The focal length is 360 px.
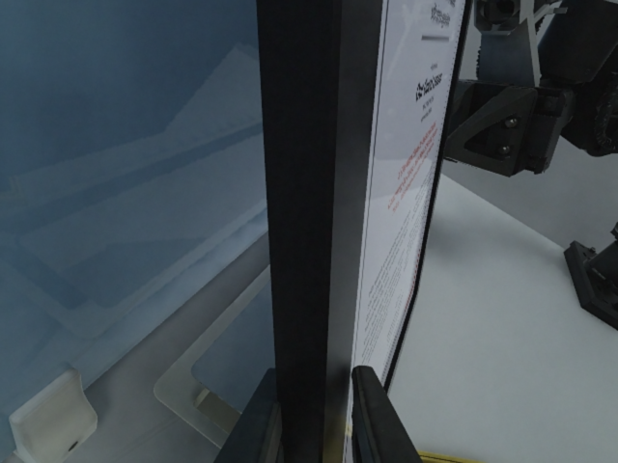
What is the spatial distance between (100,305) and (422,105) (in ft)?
0.557

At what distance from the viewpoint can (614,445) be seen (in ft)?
1.218

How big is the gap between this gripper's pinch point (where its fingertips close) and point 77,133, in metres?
0.098

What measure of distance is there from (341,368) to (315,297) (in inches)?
1.17

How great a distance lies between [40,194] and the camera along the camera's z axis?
104mm

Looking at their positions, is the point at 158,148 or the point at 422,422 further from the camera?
the point at 422,422

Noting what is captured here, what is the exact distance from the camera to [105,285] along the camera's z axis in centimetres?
16.5

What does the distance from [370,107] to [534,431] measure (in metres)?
0.407

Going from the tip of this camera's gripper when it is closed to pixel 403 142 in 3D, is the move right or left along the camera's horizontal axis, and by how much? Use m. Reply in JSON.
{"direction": "right", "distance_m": 0.028}

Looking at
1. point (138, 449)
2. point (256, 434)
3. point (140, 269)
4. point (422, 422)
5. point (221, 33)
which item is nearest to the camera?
point (256, 434)

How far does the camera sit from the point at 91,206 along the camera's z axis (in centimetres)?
12.6

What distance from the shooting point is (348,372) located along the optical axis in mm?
91

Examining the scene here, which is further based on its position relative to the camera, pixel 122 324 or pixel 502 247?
pixel 502 247

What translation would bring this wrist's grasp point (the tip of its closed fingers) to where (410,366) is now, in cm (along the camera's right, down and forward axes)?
(9.4, 8.7, 24.1)

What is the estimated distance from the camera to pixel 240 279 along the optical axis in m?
0.333

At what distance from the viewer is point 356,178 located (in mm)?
62

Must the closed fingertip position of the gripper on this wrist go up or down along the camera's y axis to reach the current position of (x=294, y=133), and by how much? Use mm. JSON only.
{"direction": "up", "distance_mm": 55}

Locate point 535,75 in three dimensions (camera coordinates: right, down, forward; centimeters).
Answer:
(17.8, -12.3, 28.1)

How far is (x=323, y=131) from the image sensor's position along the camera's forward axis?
4.8 cm

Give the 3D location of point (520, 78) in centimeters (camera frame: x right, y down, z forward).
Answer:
(17.1, -12.4, 28.9)

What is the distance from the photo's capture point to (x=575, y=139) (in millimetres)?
357

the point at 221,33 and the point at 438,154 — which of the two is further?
the point at 438,154

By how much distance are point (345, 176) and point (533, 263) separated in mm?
680

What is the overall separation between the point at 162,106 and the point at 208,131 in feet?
0.120

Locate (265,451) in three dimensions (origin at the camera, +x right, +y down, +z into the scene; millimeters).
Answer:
(-8, 40, 64)

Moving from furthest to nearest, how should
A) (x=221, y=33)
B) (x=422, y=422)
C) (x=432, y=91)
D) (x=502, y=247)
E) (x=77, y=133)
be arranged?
(x=502, y=247)
(x=422, y=422)
(x=432, y=91)
(x=221, y=33)
(x=77, y=133)

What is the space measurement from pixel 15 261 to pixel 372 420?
0.114 metres
